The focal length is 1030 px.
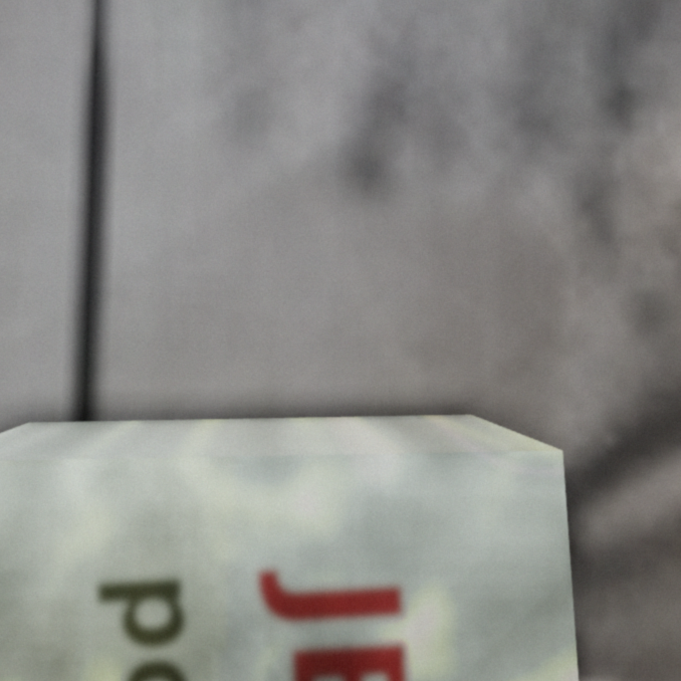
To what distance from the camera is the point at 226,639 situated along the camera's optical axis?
95 mm

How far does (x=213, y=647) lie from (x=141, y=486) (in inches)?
0.63

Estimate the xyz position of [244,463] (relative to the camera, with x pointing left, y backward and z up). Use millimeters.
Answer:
(9, -95, -11)

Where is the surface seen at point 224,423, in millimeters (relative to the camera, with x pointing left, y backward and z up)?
(15, -130, -11)

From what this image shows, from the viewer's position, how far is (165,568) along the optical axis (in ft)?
0.311

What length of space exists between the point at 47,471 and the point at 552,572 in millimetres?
47

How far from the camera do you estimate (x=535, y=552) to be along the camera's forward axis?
0.097 m

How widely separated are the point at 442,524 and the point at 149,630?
2.9cm

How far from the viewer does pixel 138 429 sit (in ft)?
0.403

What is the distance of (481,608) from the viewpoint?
0.318 feet

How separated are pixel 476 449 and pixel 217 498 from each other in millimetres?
25

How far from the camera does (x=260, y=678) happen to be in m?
0.095

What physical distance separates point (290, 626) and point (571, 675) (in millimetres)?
26

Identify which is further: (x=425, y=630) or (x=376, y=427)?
(x=376, y=427)

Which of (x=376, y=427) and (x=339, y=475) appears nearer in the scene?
(x=339, y=475)

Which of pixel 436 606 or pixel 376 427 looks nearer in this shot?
pixel 436 606

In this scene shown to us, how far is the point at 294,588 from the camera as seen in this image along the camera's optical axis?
0.096 meters

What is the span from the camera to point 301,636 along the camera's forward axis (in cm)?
9.6

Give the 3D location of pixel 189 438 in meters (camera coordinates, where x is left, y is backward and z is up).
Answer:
(0.016, -0.112, -0.011)

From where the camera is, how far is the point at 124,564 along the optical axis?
0.310 feet
